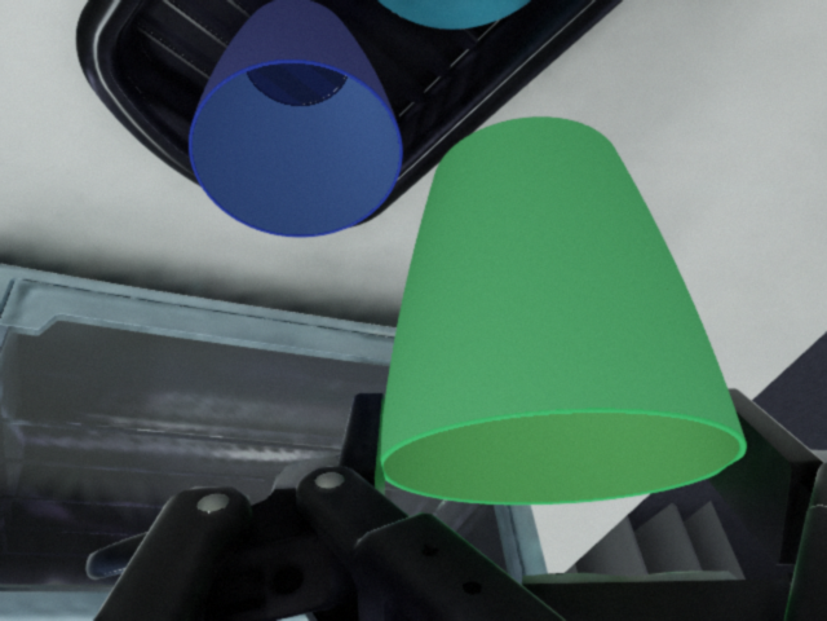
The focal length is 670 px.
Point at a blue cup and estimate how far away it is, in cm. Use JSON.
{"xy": [284, 87], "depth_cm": 31.0}
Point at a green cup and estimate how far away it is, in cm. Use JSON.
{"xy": [518, 315], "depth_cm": 12.6}
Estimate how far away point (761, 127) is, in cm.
36.6
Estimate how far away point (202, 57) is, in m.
0.296
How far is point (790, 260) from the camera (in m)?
0.451
